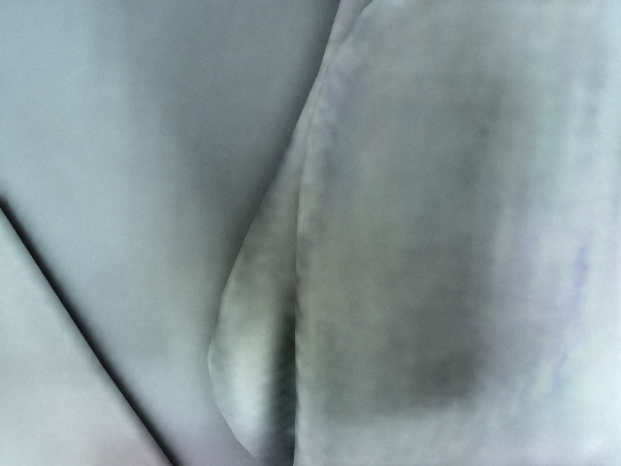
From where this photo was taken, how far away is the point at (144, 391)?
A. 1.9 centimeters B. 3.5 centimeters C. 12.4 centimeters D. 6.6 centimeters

C.

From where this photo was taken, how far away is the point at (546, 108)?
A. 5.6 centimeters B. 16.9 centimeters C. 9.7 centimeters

C.

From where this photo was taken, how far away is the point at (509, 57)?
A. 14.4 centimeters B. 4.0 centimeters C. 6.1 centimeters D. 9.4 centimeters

D.

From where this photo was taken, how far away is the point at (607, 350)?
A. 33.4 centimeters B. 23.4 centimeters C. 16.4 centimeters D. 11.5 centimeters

D.

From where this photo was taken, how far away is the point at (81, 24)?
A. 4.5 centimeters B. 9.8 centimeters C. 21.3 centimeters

B.

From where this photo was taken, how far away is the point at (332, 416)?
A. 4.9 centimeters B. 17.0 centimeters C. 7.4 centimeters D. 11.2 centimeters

D.

